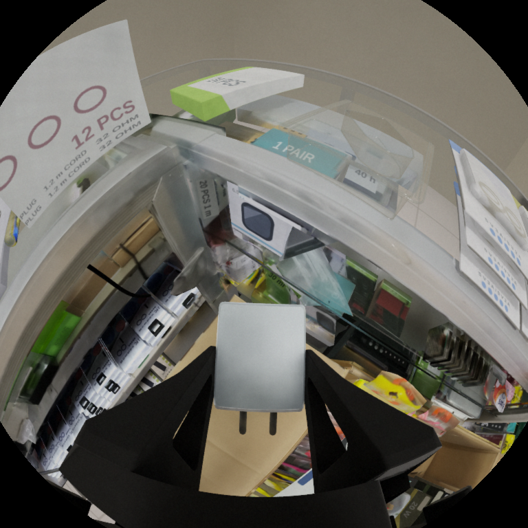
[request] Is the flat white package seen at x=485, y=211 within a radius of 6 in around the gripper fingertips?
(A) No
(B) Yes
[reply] A
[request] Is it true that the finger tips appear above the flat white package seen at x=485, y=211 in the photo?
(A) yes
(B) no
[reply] B
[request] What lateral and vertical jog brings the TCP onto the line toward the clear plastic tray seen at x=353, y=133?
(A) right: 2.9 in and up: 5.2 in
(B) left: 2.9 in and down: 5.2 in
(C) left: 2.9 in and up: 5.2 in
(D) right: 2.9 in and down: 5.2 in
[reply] A
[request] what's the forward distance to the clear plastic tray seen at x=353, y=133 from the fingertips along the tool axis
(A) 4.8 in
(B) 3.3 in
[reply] B
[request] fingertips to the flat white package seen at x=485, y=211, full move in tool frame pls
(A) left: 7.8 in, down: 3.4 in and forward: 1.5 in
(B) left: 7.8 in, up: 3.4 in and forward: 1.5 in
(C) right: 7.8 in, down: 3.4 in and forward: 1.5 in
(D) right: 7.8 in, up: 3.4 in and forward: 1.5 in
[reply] D
